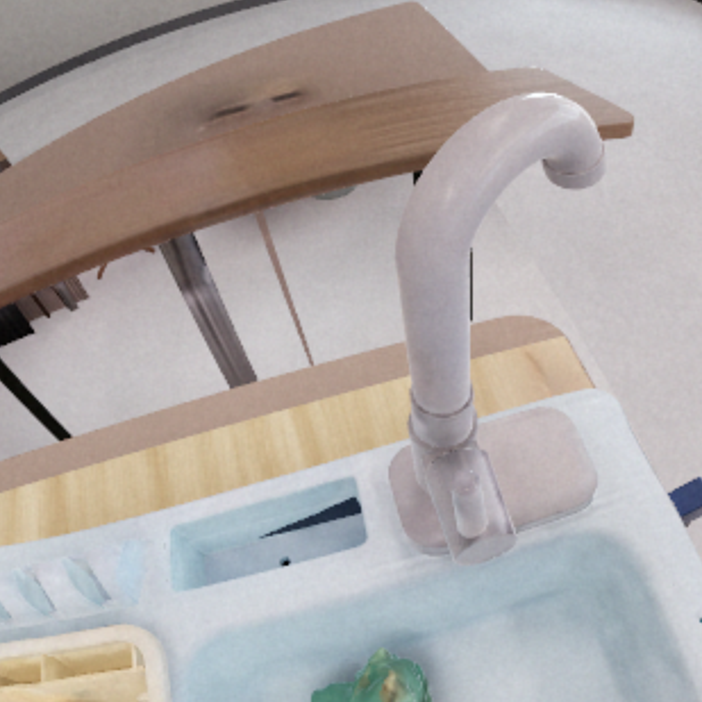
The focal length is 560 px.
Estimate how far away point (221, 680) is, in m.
0.23
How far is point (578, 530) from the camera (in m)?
0.24
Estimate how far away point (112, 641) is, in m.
0.21
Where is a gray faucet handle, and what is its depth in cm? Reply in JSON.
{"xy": [464, 519], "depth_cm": 17.0}
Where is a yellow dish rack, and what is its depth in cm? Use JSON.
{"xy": [55, 675], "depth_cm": 21.4}
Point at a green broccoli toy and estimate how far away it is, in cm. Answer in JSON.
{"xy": [396, 689], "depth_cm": 21.5}
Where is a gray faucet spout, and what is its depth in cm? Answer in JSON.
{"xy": [494, 162], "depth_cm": 12.4}
